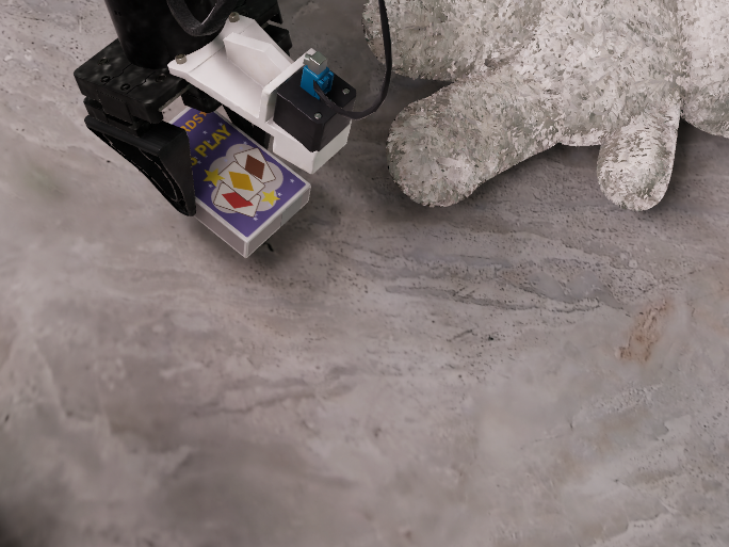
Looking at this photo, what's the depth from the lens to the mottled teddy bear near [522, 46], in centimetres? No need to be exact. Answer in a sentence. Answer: The depth is 82 centimeters.
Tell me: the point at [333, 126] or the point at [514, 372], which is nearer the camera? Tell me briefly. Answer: the point at [333, 126]
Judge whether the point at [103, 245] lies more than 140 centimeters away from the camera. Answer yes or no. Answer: No
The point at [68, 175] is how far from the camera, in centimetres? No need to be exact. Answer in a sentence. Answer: Its depth is about 79 centimeters.
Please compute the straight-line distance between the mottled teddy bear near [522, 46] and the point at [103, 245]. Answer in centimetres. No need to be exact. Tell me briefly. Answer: Close to 29 centimeters.
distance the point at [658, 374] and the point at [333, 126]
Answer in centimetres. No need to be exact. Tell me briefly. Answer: Roughly 27 centimeters in a straight line.
